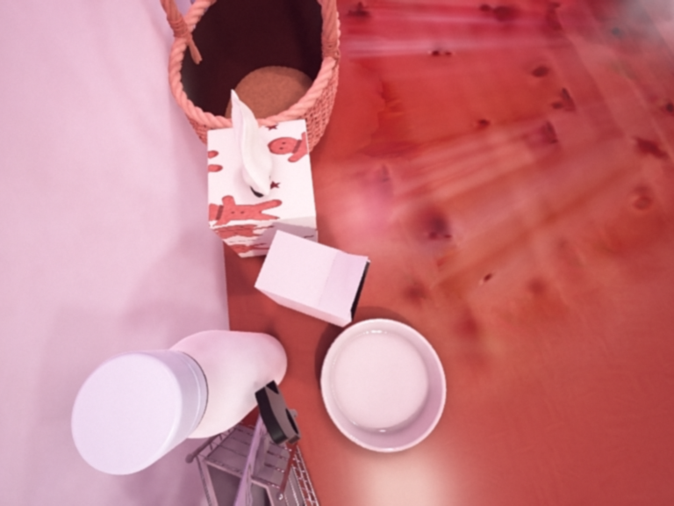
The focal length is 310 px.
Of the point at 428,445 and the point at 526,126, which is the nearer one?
the point at 428,445

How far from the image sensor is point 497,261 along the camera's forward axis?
1.410 feet

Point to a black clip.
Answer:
(276,411)

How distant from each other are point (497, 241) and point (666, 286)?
0.686ft

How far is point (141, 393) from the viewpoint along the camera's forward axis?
0.127 meters

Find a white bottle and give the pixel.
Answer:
(223, 370)

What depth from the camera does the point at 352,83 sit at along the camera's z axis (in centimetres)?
49.9

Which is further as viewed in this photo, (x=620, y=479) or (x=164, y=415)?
(x=620, y=479)

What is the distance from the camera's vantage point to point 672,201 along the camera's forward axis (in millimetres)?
461

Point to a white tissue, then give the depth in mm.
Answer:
(247,125), 253 mm

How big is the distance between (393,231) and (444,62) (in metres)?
0.301

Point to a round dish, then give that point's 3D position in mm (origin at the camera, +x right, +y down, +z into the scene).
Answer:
(360, 382), at (25, 156, 376)

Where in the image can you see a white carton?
(312, 271)

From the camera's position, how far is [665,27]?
544 mm

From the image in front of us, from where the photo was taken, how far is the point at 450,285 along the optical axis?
41.9 centimetres

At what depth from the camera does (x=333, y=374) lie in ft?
1.238

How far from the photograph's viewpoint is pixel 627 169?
1.550 ft

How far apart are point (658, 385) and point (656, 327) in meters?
0.068

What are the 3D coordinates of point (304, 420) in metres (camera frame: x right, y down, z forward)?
(-0.042, 0.200, 0.368)

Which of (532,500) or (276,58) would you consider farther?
(276,58)

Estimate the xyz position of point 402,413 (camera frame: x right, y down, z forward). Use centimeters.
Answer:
(7.3, 18.7, 37.0)

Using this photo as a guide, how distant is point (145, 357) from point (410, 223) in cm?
37.0
